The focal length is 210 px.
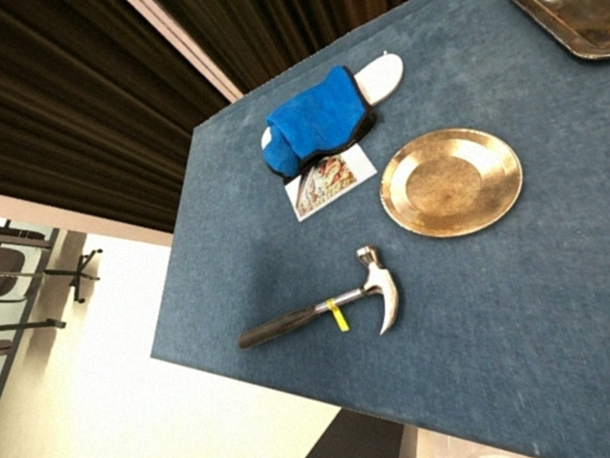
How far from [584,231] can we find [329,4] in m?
0.593

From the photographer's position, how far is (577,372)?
0.176 meters

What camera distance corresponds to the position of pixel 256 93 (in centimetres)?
51.3

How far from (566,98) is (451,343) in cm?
28.9

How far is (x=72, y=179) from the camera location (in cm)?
64.1

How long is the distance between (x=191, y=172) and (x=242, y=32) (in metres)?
0.366

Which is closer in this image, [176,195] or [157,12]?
[157,12]

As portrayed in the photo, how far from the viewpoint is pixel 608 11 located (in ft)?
0.738

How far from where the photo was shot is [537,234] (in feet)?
0.688

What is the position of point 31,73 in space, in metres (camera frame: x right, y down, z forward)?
(-0.597, -0.339, 0.458)

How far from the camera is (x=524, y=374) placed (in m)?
0.190

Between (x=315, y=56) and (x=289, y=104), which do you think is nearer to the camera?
(x=289, y=104)

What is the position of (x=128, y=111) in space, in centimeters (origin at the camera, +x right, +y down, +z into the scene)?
(-48.9, -32.6, 58.1)

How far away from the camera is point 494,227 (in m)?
0.227

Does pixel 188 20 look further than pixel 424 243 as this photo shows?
Yes

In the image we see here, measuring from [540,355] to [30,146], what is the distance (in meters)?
1.043

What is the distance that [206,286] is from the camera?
0.427 metres
